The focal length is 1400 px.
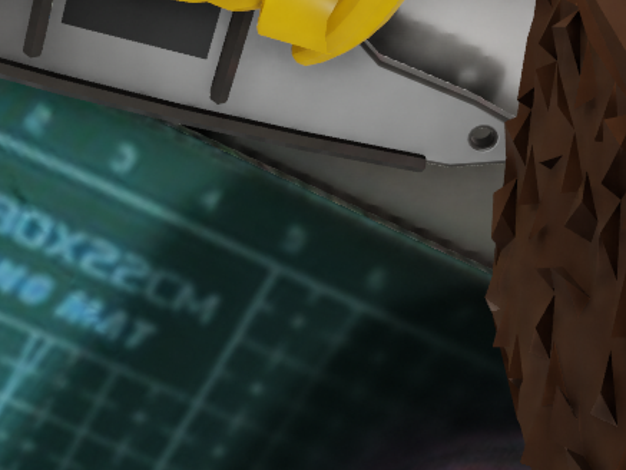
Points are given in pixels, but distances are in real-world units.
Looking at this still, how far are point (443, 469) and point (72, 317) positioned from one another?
47mm

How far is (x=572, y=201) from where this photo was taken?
0.072m

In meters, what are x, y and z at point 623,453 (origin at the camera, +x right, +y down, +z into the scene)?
(0.013, 0.009, 0.059)

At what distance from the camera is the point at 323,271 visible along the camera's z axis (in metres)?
0.151

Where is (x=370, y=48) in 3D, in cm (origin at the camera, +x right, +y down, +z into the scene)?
(0.5, -1.8, 13.2)

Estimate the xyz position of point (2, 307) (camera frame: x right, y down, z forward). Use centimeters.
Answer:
(-3.4, 0.8, 15.2)

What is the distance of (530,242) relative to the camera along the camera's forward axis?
0.261ft

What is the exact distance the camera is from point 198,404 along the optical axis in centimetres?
16.0

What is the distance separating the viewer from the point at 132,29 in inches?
5.09

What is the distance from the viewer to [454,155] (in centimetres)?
13.8

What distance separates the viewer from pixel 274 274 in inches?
5.95

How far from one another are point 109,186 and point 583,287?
0.274 ft

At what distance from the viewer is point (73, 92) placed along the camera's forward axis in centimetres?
13.1

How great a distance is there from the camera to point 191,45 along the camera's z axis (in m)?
0.130
